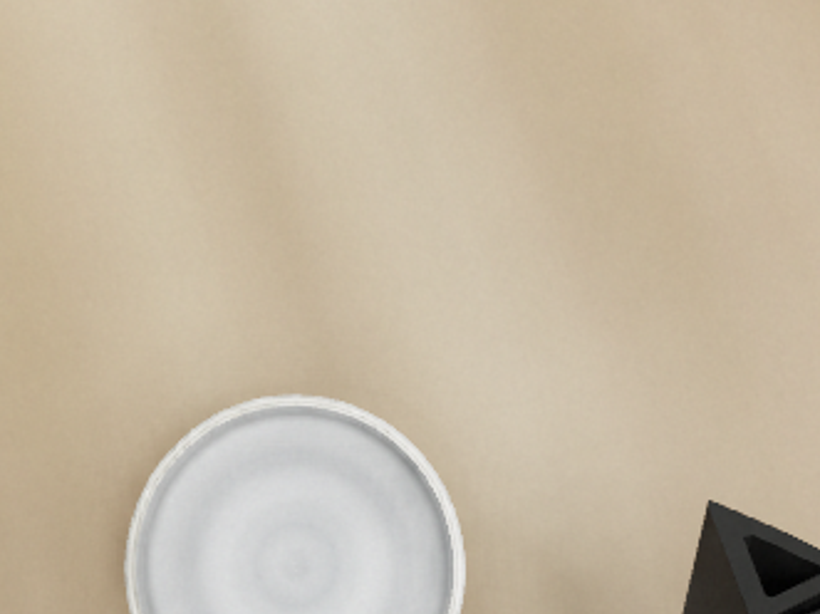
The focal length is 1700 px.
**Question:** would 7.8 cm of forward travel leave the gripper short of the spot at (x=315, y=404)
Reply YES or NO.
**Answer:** NO

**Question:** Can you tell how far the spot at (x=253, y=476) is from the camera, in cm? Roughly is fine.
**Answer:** 17 cm

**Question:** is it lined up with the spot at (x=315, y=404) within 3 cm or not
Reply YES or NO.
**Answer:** YES

